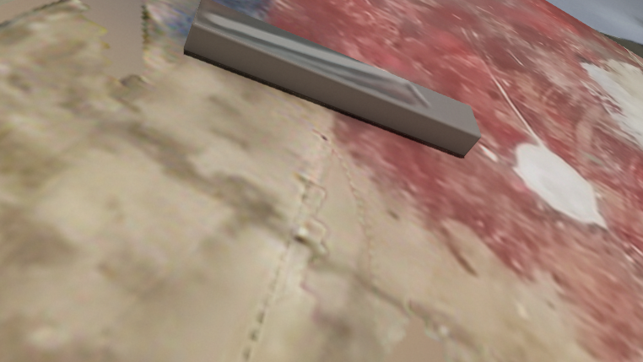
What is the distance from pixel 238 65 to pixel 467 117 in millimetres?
49

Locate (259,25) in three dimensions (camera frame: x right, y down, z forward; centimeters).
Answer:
(-1.2, -3.0, 10.3)

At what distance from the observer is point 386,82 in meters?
0.11

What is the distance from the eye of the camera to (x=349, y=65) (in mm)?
108

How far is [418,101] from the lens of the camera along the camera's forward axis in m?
0.11

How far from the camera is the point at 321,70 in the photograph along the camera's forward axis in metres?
0.10

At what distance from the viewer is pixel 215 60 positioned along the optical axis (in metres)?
0.10

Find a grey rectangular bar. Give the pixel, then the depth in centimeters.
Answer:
(404, 97), 10.9 centimeters

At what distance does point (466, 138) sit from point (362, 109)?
23 mm

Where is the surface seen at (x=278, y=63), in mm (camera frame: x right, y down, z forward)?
(-8, -22, 100)

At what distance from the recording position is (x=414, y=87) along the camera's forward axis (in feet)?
0.37

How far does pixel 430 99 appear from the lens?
0.11 metres

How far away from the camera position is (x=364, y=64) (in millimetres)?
111
